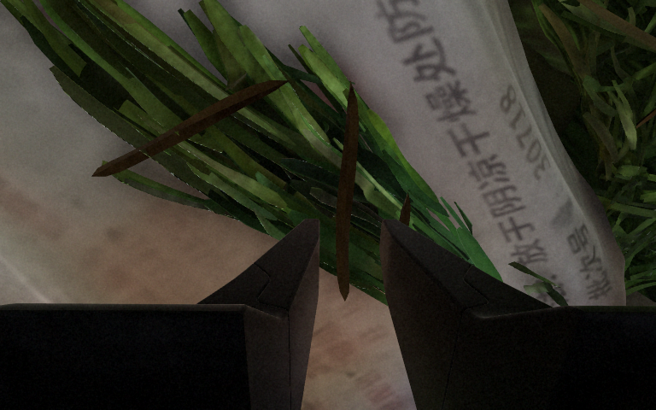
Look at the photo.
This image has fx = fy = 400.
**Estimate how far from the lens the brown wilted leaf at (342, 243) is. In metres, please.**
about 0.139 metres

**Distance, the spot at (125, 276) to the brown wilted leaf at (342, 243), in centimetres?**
about 10.2 centimetres

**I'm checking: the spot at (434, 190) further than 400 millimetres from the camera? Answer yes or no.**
no

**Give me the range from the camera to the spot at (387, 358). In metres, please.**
about 0.201 metres

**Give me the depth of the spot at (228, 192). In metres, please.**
about 0.131 metres

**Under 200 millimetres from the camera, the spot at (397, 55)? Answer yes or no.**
yes

